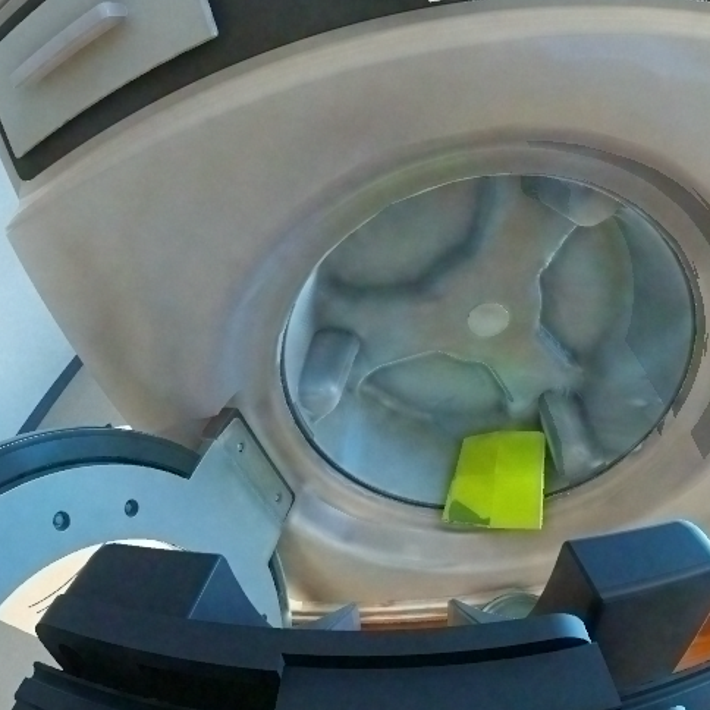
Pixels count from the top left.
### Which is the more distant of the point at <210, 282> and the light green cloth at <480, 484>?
light green cloth at <480, 484>

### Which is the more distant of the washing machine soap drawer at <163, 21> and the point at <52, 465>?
point at <52, 465>

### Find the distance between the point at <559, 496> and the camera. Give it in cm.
27.0

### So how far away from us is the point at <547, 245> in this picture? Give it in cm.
24.0

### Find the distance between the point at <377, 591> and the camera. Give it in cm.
30.2

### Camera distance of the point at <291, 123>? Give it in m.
0.115

